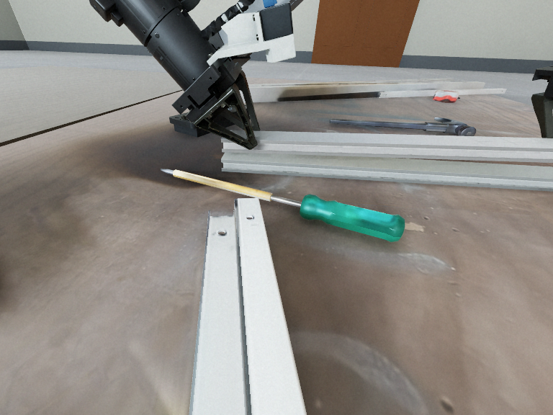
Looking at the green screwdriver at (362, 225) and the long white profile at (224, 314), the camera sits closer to the long white profile.
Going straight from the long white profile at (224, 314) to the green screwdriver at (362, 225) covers 156 mm.
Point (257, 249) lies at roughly 145 mm from the camera.
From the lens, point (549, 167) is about 369 mm away.
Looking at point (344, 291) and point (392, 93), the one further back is point (392, 93).
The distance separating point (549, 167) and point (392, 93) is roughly 674 mm.
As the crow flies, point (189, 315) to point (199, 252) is 58 mm.
